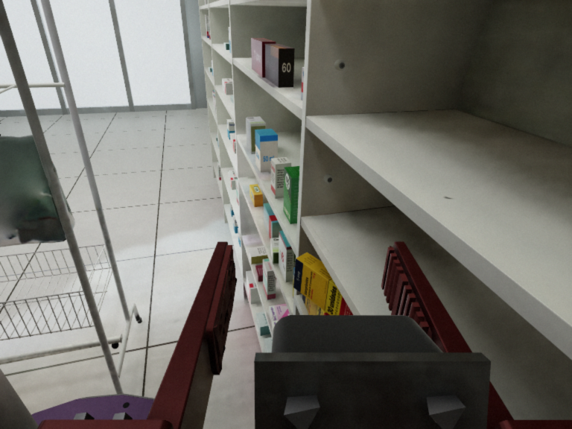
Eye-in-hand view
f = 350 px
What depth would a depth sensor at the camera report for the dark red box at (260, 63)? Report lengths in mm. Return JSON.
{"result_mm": 666}

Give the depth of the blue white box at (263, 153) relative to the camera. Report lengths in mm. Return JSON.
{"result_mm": 792}

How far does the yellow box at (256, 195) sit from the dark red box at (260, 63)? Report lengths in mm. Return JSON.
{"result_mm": 369}

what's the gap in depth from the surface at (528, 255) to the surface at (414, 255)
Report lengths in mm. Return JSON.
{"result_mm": 241}

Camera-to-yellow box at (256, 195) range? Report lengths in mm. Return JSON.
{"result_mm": 948}

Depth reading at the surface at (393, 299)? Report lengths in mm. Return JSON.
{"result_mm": 131}

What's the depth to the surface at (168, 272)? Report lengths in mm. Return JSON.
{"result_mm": 1566}

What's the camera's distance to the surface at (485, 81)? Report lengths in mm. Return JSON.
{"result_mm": 430}

